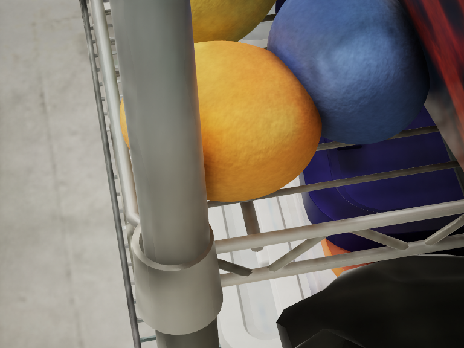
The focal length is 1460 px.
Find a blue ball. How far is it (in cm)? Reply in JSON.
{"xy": [373, 48], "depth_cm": 52.9}
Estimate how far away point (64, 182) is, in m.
1.499
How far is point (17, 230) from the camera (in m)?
1.459
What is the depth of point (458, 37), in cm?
49.3
